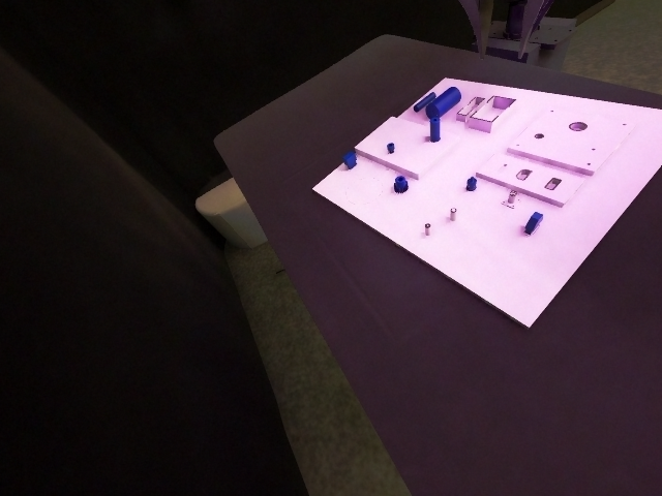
**Question:** What's the distance to the white board at pixel (487,130) from the camera position?
[A] 94 centimetres [B] 23 centimetres [C] 46 centimetres [D] 191 centimetres
**Answer:** C

**Question:** What's the distance to the large blue cylinder at pixel (453,99) from the camera position?
[A] 91 centimetres [B] 164 centimetres [C] 50 centimetres
**Answer:** C

**Question:** What's the distance to the surface at (370,316) from the camera position?
[A] 35 centimetres [B] 74 centimetres [C] 16 centimetres
**Answer:** A

**Question:** What's the distance to the surface at (413,270) from the camera position?
[A] 55 centimetres [B] 37 centimetres
**Answer:** B

**Question:** What's the distance to the surface at (505,395) from the camera position?
[A] 17 centimetres [B] 26 centimetres
**Answer:** B

**Question:** What's the distance to the surface at (497,161) from the camera position?
[A] 41 centimetres [B] 27 centimetres
**Answer:** A

**Question:** The surface at (609,411) and the surface at (627,198): which one is nearer to the camera?
[A] the surface at (609,411) [B] the surface at (627,198)
**Answer:** A

